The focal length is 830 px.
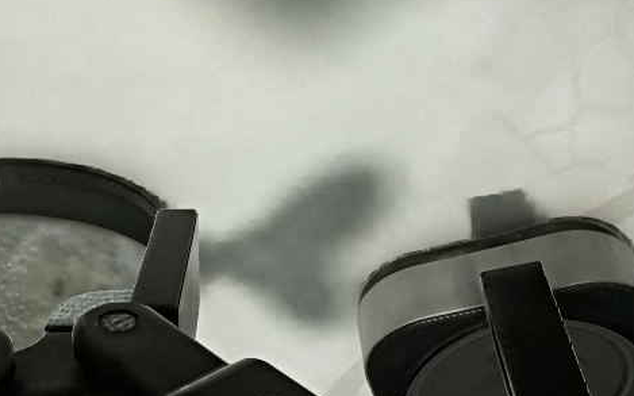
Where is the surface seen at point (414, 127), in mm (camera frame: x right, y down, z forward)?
(43, -31, 372)

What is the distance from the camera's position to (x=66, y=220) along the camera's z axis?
33.8 centimetres

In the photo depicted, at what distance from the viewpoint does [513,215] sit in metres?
0.413

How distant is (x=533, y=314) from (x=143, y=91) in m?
0.182

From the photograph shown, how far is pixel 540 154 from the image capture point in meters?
0.388

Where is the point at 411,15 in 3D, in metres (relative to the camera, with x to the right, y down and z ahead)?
(0.037, -0.073, 0.334)

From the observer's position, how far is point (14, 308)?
0.977 ft

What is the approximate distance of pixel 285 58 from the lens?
0.343 meters

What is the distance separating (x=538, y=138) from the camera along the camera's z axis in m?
0.381

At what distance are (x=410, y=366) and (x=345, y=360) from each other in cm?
7.5

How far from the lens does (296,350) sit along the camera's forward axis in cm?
47.4

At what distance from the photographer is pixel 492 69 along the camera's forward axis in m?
0.354

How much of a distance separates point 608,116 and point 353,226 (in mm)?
127

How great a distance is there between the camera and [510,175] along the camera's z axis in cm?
39.5

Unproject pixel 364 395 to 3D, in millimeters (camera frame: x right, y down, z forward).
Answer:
(28, 118, 507)
